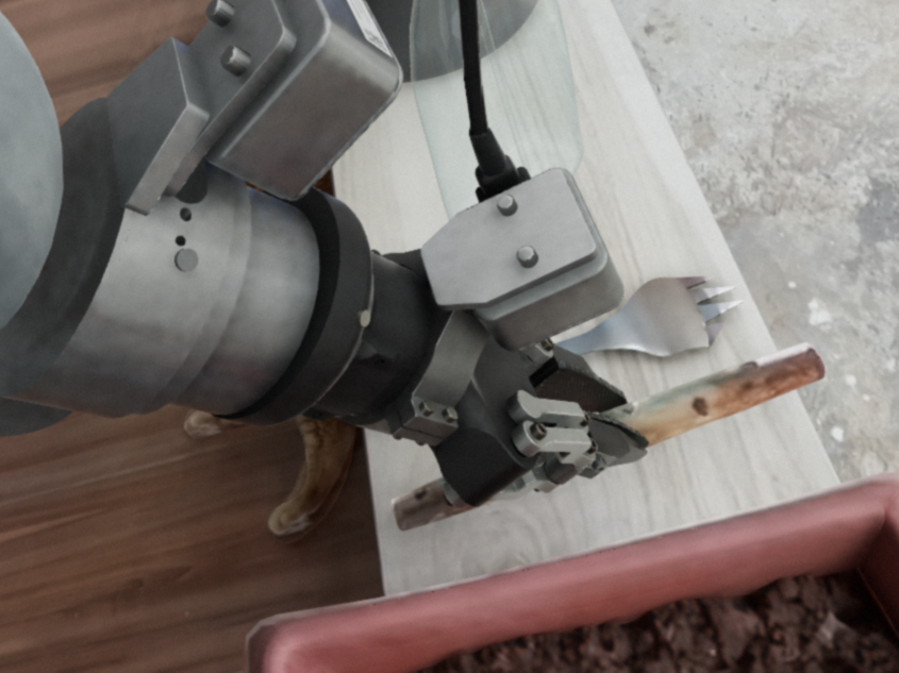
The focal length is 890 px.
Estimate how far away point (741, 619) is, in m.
0.23
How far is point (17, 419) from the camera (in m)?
0.23
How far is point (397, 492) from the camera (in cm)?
43.3
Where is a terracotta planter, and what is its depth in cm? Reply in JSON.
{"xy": [617, 576], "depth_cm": 22.9}
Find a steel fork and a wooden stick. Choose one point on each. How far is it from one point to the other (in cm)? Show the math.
Steel fork: pixel (663, 331), depth ≈ 44.4 cm
Wooden stick: pixel (671, 409), depth ≈ 37.4 cm
Difference across the image ≈ 3.0 cm
Depth difference = 44.4 - 37.4 = 7.0 cm
Straight-line distance = √(difference across the image² + depth difference²) = √(3.0² + 7.0²) = 7.6 cm
